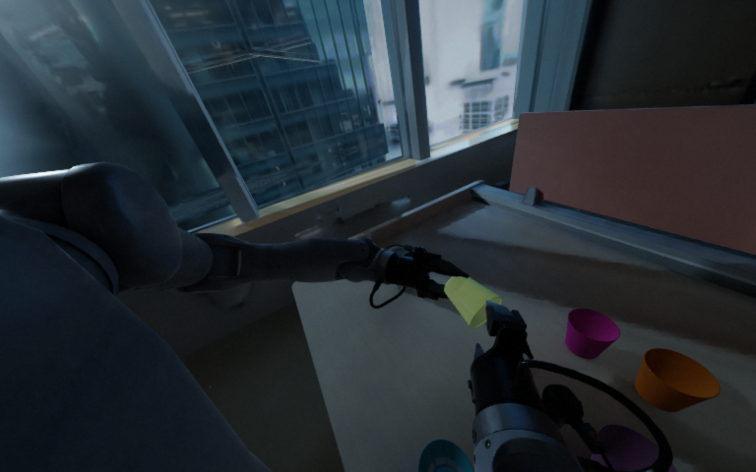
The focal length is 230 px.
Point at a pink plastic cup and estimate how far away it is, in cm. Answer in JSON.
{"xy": [585, 327], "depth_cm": 49.6}
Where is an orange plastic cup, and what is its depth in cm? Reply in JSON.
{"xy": [691, 383], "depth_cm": 37.8}
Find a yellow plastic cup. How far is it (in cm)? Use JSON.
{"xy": [461, 292], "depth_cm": 41.7}
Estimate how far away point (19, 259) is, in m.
0.097
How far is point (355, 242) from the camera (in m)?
0.533
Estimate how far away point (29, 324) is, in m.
0.091
